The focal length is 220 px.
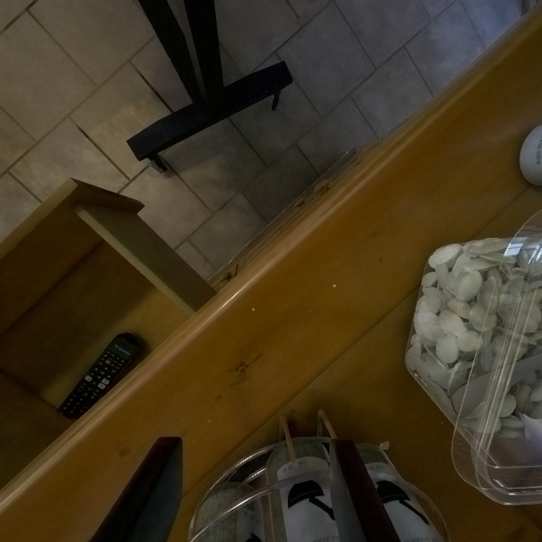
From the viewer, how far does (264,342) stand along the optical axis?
14.8cm

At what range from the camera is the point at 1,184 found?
33.36 inches

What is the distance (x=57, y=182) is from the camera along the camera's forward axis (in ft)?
2.85

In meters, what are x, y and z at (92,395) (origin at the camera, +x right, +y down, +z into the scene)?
(-0.292, 0.203, 0.364)

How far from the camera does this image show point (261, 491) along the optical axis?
0.359 feet

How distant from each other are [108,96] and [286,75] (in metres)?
0.68

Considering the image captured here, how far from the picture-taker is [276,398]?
15.6cm

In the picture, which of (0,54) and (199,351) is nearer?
(199,351)

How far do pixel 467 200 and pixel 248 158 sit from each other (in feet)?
3.04

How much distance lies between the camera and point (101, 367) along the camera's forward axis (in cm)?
36.1

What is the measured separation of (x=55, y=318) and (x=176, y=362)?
1.198 feet

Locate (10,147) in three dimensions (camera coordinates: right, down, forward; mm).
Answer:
(-976, -462, 834)

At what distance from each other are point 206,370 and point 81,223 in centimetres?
26.4

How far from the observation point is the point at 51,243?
0.862 ft

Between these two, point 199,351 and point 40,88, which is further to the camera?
point 40,88

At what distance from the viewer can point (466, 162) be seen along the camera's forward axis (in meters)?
0.15
